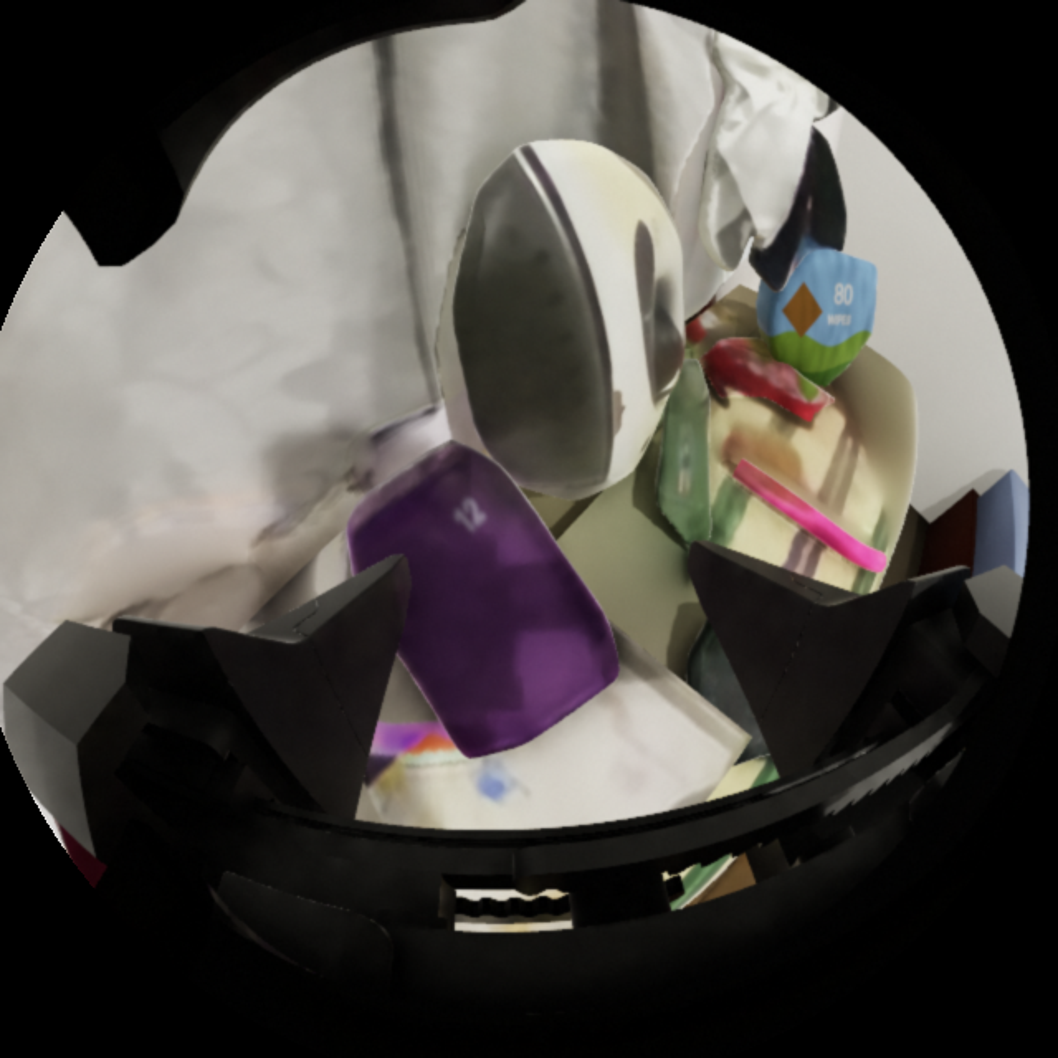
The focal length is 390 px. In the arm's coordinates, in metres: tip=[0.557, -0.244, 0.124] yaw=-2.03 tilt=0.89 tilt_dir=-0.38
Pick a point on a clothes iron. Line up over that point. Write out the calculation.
Clothes iron: at (556, 339)
Spot straight below the gripper: (557, 606)
Offset right in the image ~ 0.011 m
Offset up in the image ~ 0.106 m
Image right, in the arm's axes = (cos(yaw), sin(yaw)) = (cos(-2.03), sin(-2.03)) = (-0.443, -0.896)
Image up, in the arm's axes = (-sin(yaw), cos(yaw)) = (0.896, -0.443)
Move = offset right * image right + offset up * image up = 0.011 * (-0.443, -0.896) + 0.106 * (0.896, -0.443) = (0.090, -0.057) m
Target = tip + move = (0.557, -0.244) + (0.090, -0.057) = (0.647, -0.301) m
Length of the move = sqrt(0.090**2 + (-0.057)**2) = 0.107 m
Lined up before the move (within 0.02 m)? 0.107 >= 0.02, so no
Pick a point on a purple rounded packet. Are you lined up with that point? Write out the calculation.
Purple rounded packet: at (493, 686)
Spot straight below the gripper: (557, 606)
Offset right in the image ~ -0.027 m
Offset up in the image ~ -0.030 m
Image right, in the arm's axes = (cos(yaw), sin(yaw)) = (cos(-2.03), sin(-2.03)) = (-0.443, -0.896)
Image up, in the arm's axes = (-sin(yaw), cos(yaw)) = (0.896, -0.443)
Move = offset right * image right + offset up * image up = -0.027 * (-0.443, -0.896) + (-0.030) * (0.896, -0.443) = (-0.015, 0.037) m
Target = tip + move = (0.557, -0.244) + (-0.015, 0.037) = (0.542, -0.207) m
Length of the move = sqrt((-0.015)**2 + 0.037**2) = 0.040 m
Lined up (within 0.02 m)? 0.040 >= 0.02, so no
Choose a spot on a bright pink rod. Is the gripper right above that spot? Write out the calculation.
Bright pink rod: at (817, 524)
Spot straight below the gripper: (557, 606)
Offset right in the image ~ 0.220 m
Offset up in the image ~ 0.065 m
Image right, in the arm's axes = (cos(yaw), sin(yaw)) = (cos(-2.03), sin(-2.03)) = (-0.443, -0.896)
Image up, in the arm's axes = (-sin(yaw), cos(yaw)) = (0.896, -0.443)
Move = offset right * image right + offset up * image up = 0.220 * (-0.443, -0.896) + 0.065 * (0.896, -0.443) = (-0.039, -0.226) m
Target = tip + move = (0.557, -0.244) + (-0.039, -0.226) = (0.518, -0.470) m
Length of the move = sqrt((-0.039)**2 + (-0.226)**2) = 0.229 m
Lined up (within 0.02 m)? 0.229 >= 0.02, so no
